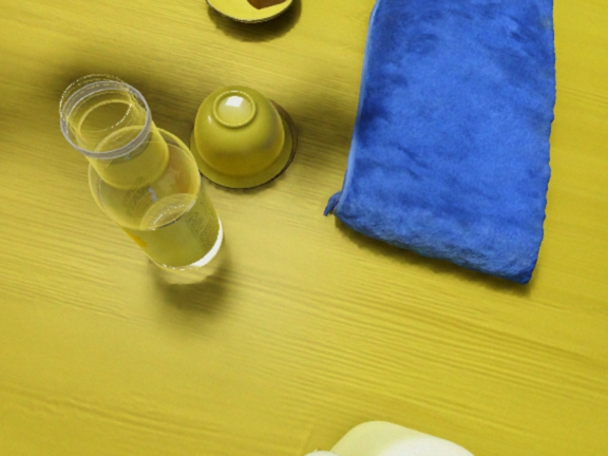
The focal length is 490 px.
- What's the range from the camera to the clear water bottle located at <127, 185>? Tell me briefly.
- Depth: 27.1 centimetres.
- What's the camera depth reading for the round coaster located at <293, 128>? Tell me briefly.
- Close to 44.5 centimetres.
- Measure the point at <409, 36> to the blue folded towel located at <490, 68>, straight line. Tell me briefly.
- Straight line: 8.1 centimetres.
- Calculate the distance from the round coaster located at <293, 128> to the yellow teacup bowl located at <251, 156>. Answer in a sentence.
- They're about 6.8 centimetres apart.
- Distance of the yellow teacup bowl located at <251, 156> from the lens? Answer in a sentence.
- That's 39.7 centimetres.
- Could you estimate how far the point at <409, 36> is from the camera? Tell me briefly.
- Depth: 45.3 centimetres.
